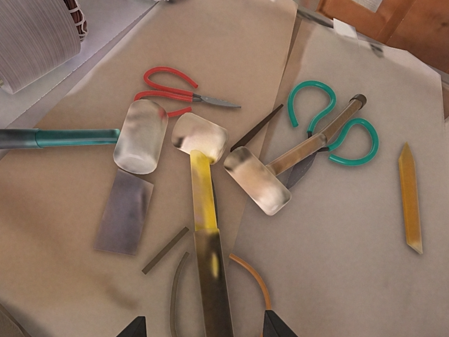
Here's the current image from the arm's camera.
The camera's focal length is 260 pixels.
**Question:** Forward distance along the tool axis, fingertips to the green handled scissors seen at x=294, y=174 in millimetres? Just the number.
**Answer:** 242

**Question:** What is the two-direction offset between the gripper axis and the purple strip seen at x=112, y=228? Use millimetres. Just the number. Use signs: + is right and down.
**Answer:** [-109, 48]

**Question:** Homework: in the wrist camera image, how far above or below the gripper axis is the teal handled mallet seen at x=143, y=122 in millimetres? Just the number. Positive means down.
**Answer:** -64

